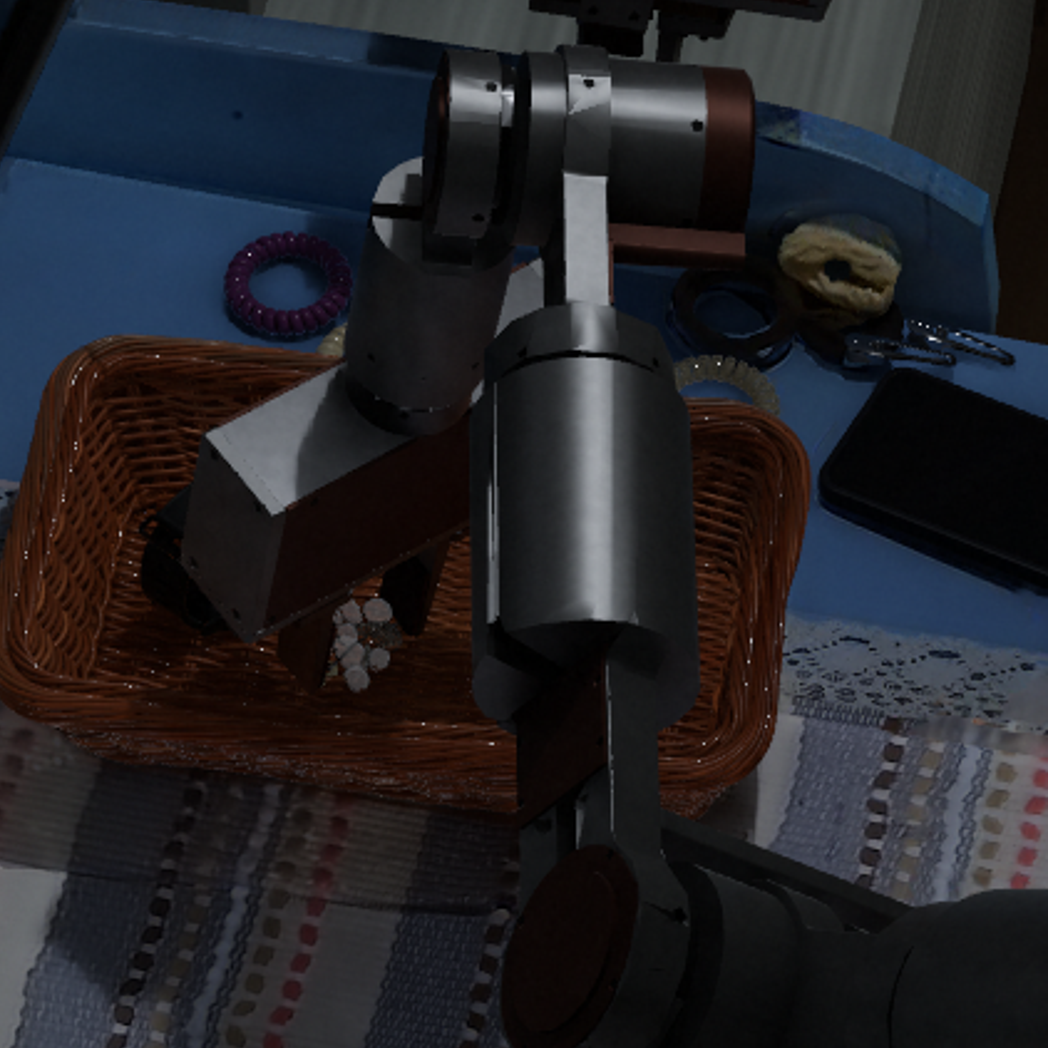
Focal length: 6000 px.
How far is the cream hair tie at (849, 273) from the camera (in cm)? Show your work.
Real size ≈ 4.9 cm
Edges: (777, 252), (894, 286)
Size in pixels = √((894 − 777)² + (286 − 252)²) = 122 px
Distance from the camera = focal length × real size / size in pixels = 6000 × 4.9 / 122 = 241.0 cm
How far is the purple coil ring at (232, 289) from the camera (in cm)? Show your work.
Real size ≈ 5.2 cm
Edges: (223, 283), (352, 283)
Size in pixels = 352 − 223 = 129 px
Distance from the camera = focal length × real size / size in pixels = 6000 × 5.2 / 129 = 241.9 cm
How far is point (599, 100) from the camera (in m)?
2.00
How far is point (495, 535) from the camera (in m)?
1.91
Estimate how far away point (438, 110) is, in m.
2.01
